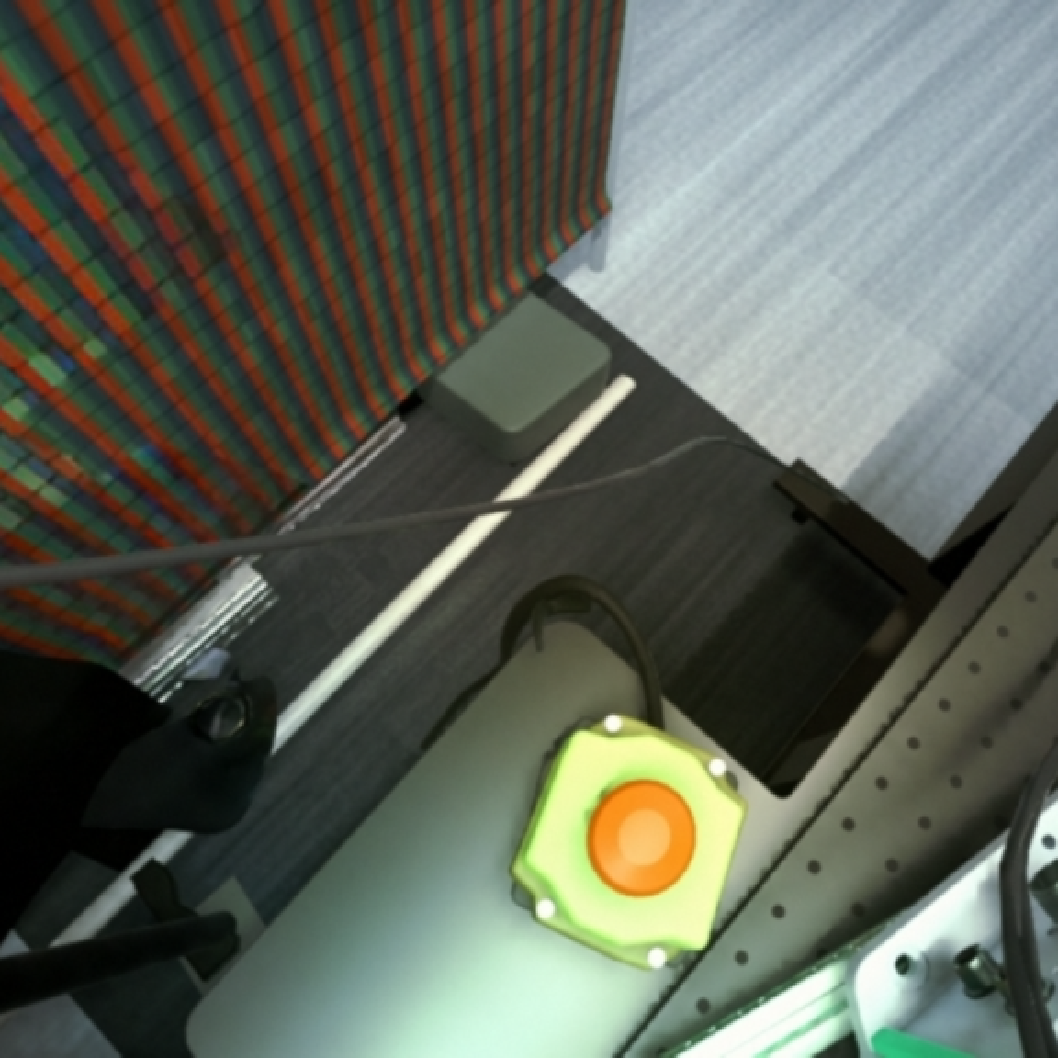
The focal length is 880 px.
Give me the depth of the stop button at pixel [643, 792]. Give it in centimeters. Answer: About 32.8 centimetres
how wide the stop button at pixel [643, 792] is? Give it in centimeters. Answer: About 8.3 centimetres
